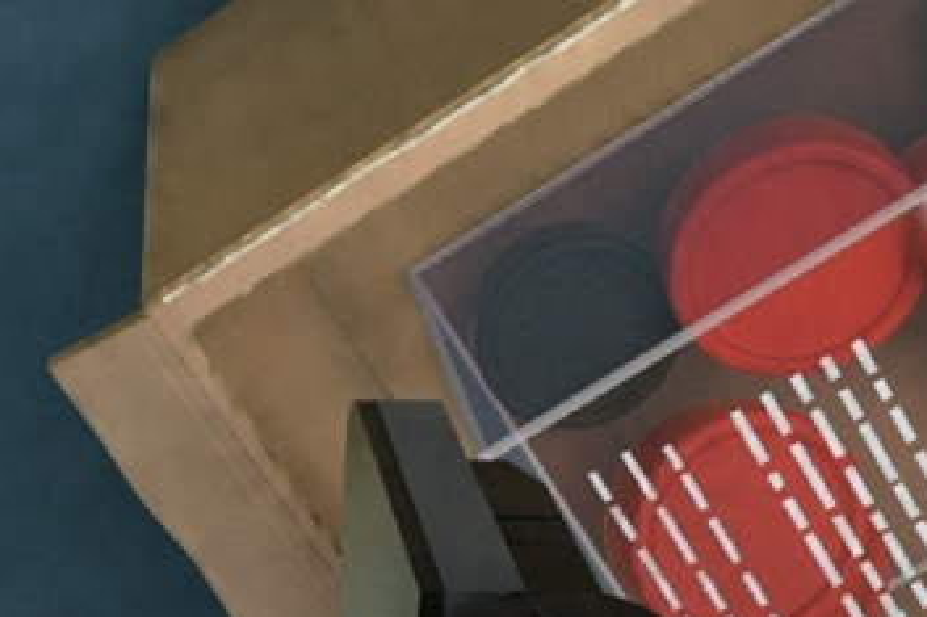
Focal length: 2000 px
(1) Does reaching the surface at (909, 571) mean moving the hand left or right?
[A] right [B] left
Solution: A
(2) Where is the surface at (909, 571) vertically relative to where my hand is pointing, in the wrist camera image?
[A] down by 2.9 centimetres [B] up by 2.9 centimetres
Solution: A
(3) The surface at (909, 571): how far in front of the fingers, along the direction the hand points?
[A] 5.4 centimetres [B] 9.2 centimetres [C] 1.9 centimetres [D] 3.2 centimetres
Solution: A
